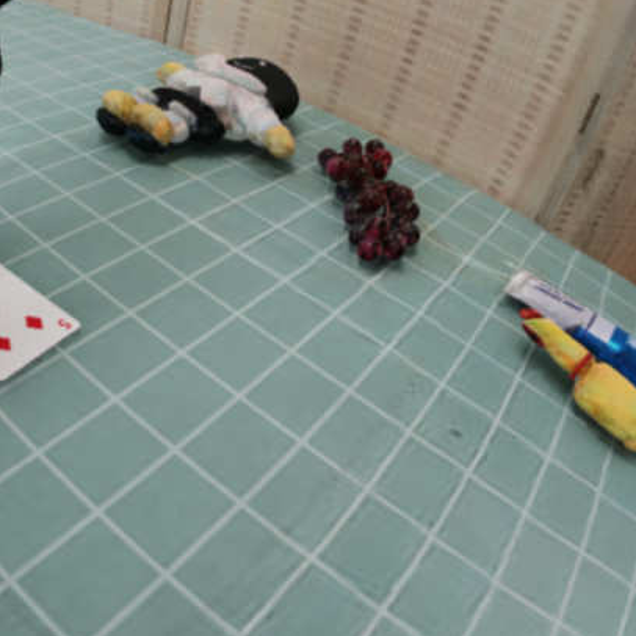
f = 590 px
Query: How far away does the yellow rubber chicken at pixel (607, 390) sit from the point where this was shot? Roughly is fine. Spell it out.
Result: thirty-four centimetres
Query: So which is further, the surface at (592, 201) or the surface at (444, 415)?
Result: the surface at (592, 201)
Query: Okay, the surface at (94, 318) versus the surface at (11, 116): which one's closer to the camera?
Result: the surface at (94, 318)
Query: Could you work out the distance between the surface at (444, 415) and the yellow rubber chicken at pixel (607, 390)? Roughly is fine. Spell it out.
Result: eleven centimetres
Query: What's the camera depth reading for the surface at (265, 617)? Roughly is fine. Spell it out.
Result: twenty-one centimetres
